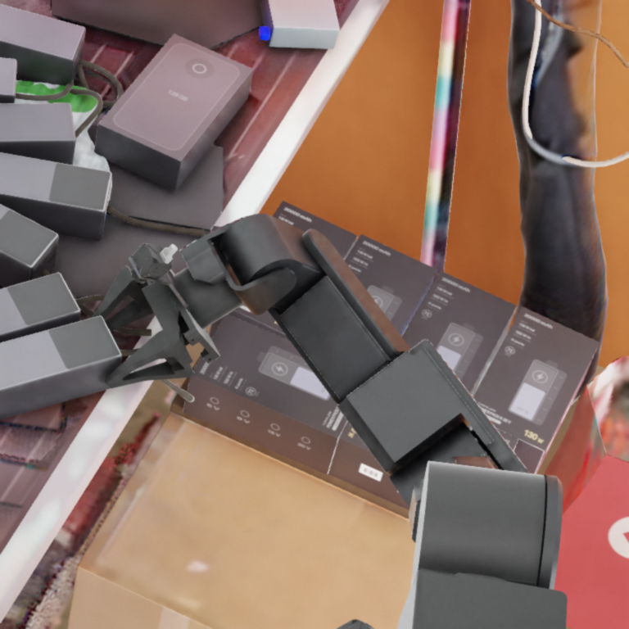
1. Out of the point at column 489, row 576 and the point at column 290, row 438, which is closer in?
Looks like the point at column 489, row 576.
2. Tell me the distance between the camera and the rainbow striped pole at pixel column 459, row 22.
10 feet.
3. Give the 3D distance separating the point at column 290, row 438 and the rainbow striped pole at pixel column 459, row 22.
Roughly 2 feet in a straight line.
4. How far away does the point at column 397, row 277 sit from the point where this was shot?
Its depth is about 10 feet.
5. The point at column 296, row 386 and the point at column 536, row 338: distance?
Around 1 foot.
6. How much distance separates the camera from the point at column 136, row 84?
Estimated at 8 feet.
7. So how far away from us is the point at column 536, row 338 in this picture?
It's about 10 feet away.
